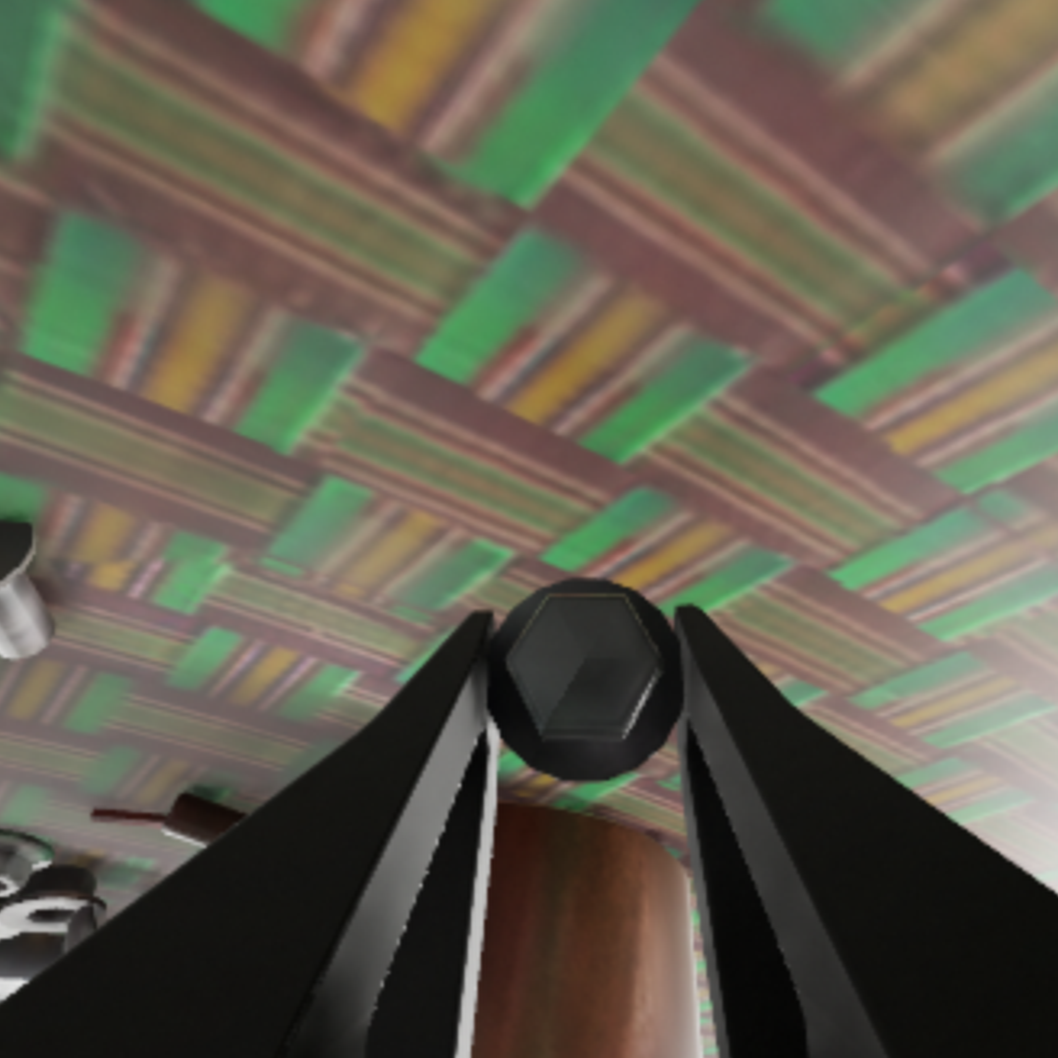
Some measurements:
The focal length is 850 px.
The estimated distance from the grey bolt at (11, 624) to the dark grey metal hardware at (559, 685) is 109 mm.
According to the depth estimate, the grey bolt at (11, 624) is 145 mm from the camera.
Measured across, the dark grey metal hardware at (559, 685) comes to 24 mm.
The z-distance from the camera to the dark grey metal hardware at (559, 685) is 95 mm.
